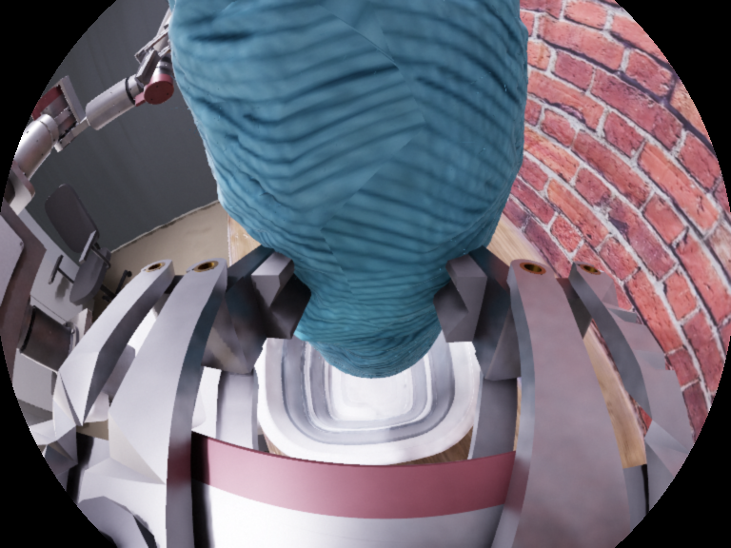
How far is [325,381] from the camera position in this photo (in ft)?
1.31

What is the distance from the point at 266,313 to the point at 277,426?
0.21 m

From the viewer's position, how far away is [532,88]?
0.37 meters

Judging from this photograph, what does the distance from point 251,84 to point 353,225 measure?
34 millimetres

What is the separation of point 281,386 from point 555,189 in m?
0.66

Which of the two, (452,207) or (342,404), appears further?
(342,404)

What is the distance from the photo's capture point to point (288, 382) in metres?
0.28

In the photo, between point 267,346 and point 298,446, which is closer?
point 298,446

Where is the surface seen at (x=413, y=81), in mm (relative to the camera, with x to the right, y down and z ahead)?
(7, -28, 29)

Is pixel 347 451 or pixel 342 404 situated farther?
pixel 342 404

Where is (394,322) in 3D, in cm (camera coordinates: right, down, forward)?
(1.0, 1.8, 9.1)

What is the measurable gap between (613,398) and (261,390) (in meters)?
0.70

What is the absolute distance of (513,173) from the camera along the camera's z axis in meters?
0.06

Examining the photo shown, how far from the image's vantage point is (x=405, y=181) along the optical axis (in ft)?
0.14

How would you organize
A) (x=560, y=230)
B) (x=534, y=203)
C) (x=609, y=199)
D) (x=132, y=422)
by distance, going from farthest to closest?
1. (x=534, y=203)
2. (x=560, y=230)
3. (x=609, y=199)
4. (x=132, y=422)

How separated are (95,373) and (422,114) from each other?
61 millimetres

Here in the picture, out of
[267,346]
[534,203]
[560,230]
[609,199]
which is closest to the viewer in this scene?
[267,346]

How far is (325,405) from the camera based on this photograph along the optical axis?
367 mm

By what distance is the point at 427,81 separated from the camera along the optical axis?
29 millimetres

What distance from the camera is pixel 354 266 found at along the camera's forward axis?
6.4 cm

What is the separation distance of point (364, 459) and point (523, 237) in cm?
64.1

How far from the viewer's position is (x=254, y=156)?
0.136 feet

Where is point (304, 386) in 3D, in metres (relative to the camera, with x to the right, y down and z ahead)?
(-0.083, 0.153, 0.317)
